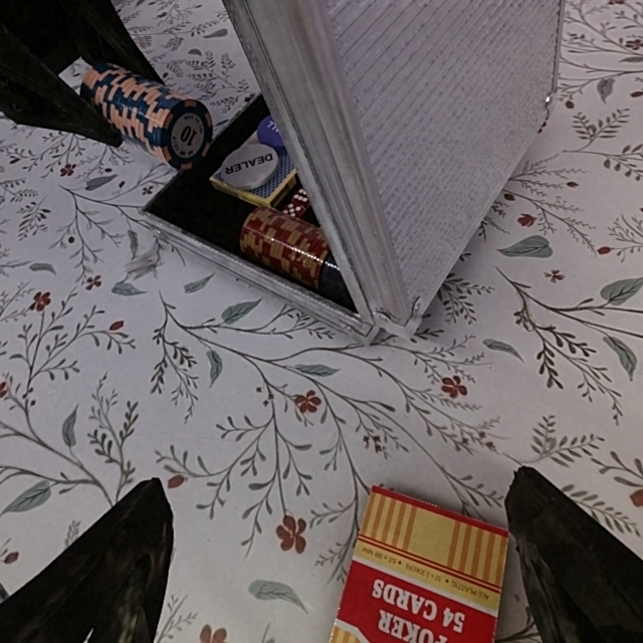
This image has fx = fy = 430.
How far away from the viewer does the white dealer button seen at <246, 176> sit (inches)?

13.2

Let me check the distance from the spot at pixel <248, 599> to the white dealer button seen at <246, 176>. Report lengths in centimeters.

28.0

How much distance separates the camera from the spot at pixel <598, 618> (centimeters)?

6.6

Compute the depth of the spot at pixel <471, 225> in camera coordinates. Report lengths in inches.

9.8

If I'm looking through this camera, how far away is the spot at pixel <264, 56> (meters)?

0.129

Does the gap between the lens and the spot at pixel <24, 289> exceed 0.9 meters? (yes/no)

No

